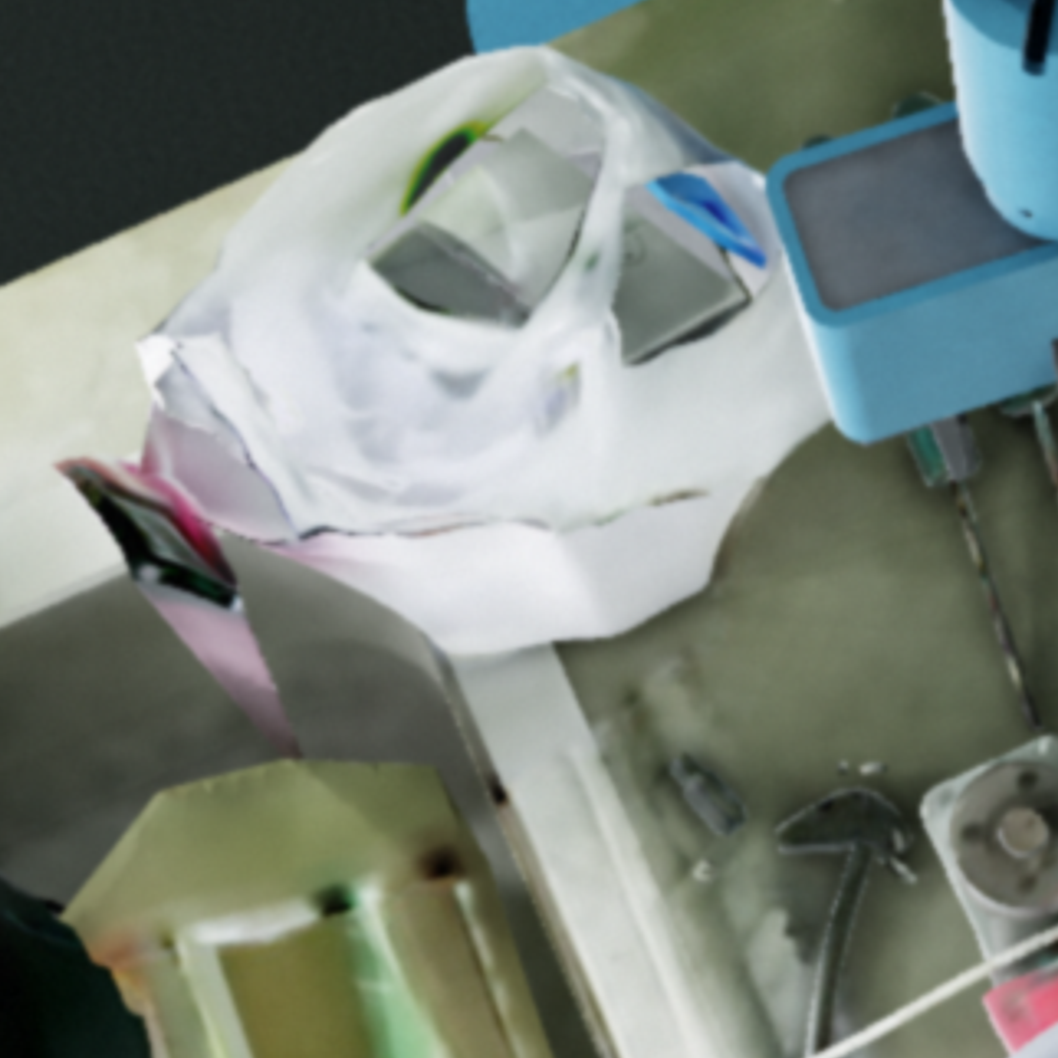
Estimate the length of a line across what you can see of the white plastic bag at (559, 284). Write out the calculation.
Actual span ≈ 17.6 cm
Opposite edges: (332, 577), (685, 122)
Span in the image = √((685 − 332)² + (577 − 122)²) = 576 px
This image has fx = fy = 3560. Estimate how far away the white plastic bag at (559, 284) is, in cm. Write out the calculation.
Distance from the camera = focal length × actual span ÷ span in the image = 3560 × 17.6 ÷ 576 = 108.8 cm
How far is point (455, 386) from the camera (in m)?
1.06
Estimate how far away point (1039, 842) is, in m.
1.05
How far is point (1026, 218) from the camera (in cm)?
84.2
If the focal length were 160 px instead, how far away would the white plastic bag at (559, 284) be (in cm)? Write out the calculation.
Distance from the camera = focal length × actual span ÷ span in the image = 160 × 17.6 ÷ 576 = 4.9 cm
